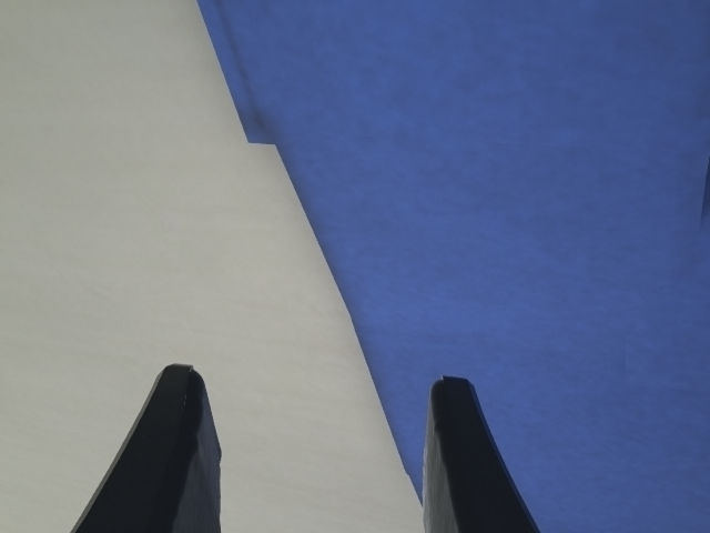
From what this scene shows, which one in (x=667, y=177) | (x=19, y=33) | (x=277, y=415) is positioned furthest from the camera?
(x=277, y=415)

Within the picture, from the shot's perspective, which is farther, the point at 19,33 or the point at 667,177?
the point at 19,33

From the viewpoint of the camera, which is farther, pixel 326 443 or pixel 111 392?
pixel 111 392

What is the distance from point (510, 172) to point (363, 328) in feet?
0.25

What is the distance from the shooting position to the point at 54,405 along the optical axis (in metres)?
0.34

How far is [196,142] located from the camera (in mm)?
191

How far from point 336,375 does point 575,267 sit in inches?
4.12

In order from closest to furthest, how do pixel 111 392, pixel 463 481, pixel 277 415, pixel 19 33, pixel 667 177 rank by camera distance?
1. pixel 463 481
2. pixel 667 177
3. pixel 19 33
4. pixel 277 415
5. pixel 111 392

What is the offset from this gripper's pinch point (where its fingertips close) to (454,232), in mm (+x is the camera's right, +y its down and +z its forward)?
(25, -32, 43)

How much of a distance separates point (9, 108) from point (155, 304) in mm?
75

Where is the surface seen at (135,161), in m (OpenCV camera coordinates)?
(-0.056, -0.027, 0.204)

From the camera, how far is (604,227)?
14.6 cm

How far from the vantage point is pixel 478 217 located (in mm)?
156

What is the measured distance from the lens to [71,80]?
0.19 m

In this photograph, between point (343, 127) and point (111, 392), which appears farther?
point (111, 392)

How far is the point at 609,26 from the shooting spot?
11.5cm

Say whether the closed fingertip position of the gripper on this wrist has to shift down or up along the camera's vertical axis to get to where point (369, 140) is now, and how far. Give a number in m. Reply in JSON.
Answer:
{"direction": "up", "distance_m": 0.048}

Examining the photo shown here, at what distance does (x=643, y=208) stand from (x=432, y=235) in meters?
0.04

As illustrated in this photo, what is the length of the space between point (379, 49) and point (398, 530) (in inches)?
8.90

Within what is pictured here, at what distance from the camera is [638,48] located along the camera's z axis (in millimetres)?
116

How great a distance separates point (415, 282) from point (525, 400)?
0.05 meters

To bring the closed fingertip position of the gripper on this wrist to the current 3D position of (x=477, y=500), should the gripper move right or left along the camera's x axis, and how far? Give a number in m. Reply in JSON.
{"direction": "right", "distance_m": 0.020}

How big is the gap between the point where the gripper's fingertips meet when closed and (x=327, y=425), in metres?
0.15

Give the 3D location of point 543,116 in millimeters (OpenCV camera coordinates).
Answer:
(31, -25, 131)

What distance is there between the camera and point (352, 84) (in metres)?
0.14

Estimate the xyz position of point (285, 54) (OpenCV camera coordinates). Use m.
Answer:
(-0.012, -0.037, 0.139)

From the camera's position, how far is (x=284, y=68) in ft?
0.47
